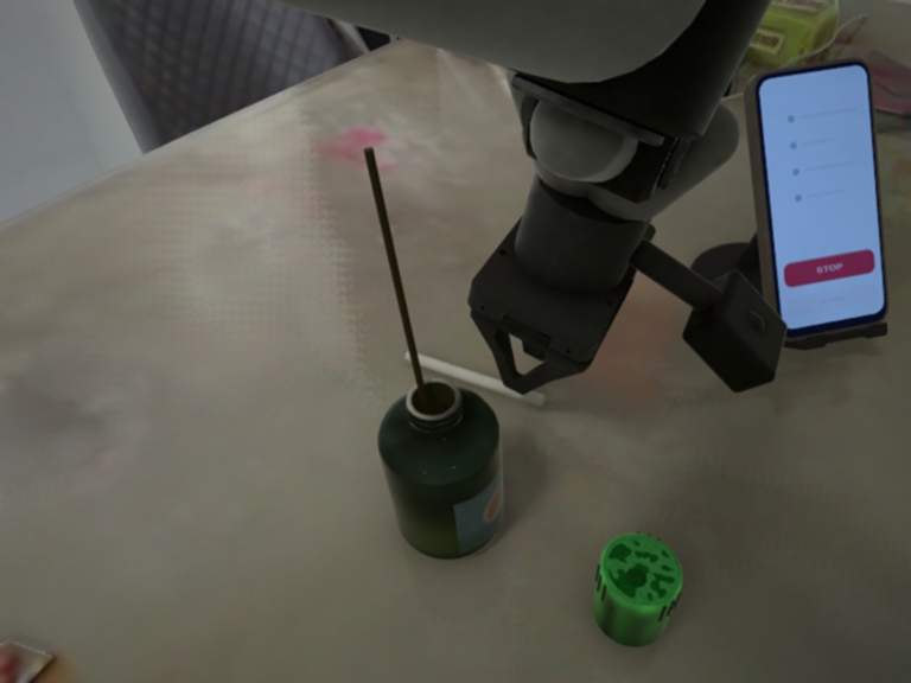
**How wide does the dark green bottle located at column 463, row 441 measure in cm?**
I'd say 5.7 cm.

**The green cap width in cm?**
Roughly 3.6 cm.

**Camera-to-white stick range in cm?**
Close to 42.6 cm.

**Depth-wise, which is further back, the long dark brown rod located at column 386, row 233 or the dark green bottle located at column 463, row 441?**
I'd go with the dark green bottle.

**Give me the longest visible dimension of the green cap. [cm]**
5.7 cm, roughly.

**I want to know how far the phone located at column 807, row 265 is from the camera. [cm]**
About 40.3 cm.

